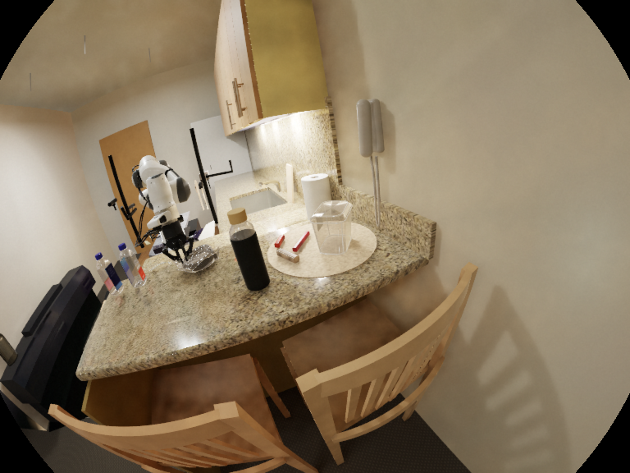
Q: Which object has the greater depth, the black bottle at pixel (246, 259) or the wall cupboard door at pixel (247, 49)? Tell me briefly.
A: The more distant is the wall cupboard door.
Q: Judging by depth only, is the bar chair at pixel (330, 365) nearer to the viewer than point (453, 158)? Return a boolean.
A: false
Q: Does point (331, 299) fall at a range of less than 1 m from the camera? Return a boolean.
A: true
